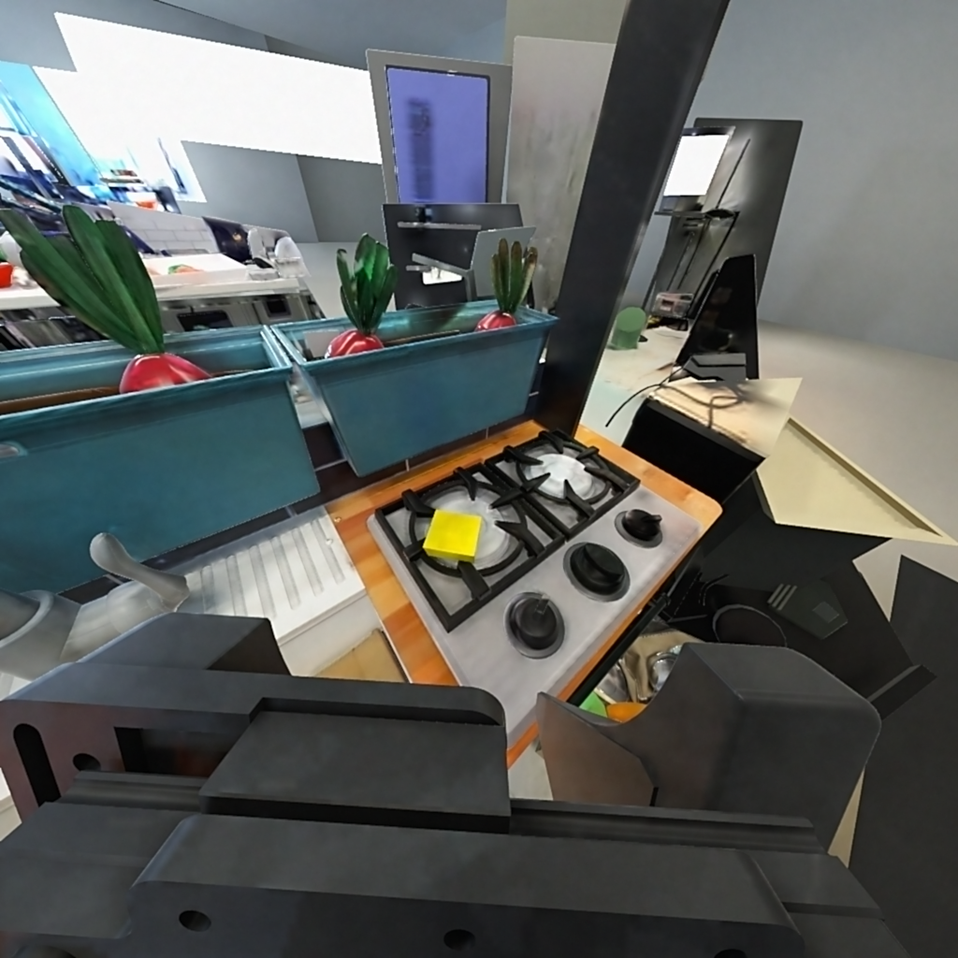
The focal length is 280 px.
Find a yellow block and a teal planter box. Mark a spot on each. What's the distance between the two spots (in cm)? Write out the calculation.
Yellow block: pixel (460, 532), depth ≈ 23.0 cm
Teal planter box: pixel (458, 390), depth ≈ 29.2 cm
Offset across the image ≈ 13.5 cm
Depth offset = 29.2 − 23.0 = 6.2 cm
Total distance = √(offset across the image² + depth offset²) = √(13.5² + 6.2²) = 14.9 cm
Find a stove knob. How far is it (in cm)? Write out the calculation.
Location: (527, 613)
Edges: (511, 631), (556, 615)
Span in the image = √((556 − 511)² + (631 − 615)²) = 48 px
Real span ≈ 3.7 cm
Distance = focal length × real span ÷ span in the image = 280 × 3.7 ÷ 48 = 21.6 cm
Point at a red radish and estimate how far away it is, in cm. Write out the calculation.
Location: (122, 290)
Edges: (75, 317), (144, 265)
Span in the image = √((144 − 75)² + (317 − 265)²) = 86 px
Real span ≈ 4.7 cm
Distance = focal length × real span ÷ span in the image = 280 × 4.7 ÷ 86 = 15.3 cm
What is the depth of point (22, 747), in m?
0.034
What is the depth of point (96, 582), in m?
0.224
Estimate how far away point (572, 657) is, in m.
0.210
